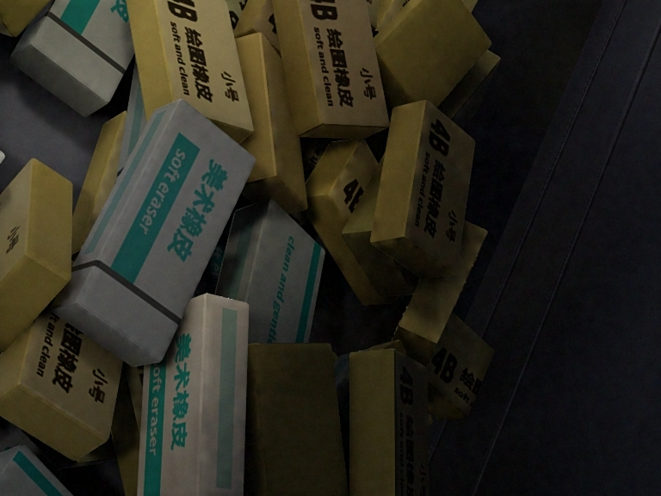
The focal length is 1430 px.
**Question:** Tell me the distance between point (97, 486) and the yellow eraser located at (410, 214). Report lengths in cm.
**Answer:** 9.3 centimetres

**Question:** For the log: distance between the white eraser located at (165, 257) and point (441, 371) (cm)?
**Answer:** 10.3 centimetres

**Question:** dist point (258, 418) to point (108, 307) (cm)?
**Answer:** 3.7 centimetres

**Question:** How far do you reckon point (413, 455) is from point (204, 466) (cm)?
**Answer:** 5.2 centimetres

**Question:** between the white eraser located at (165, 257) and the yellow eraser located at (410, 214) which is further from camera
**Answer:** The yellow eraser

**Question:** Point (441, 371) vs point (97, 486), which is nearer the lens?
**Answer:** Point (97, 486)

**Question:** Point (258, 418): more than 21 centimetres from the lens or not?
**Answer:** Yes

